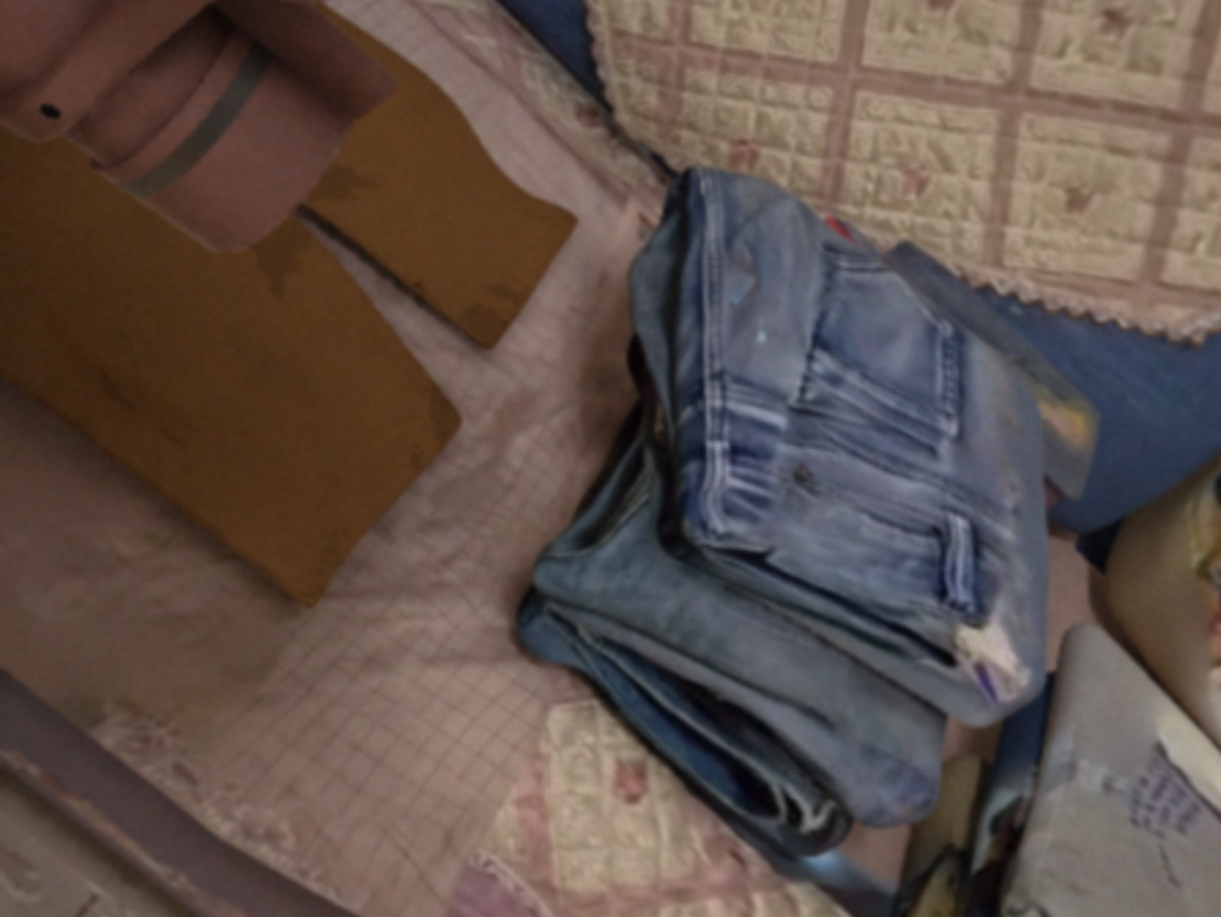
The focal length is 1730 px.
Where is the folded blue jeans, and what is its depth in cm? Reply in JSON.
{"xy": [776, 447], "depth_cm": 92.8}
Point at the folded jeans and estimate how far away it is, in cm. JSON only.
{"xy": [836, 718], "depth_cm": 95.7}
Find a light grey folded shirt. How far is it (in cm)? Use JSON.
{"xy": [1112, 874], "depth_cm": 101.1}
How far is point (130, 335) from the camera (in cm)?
89.5
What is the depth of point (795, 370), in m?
0.955
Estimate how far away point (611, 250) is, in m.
1.225
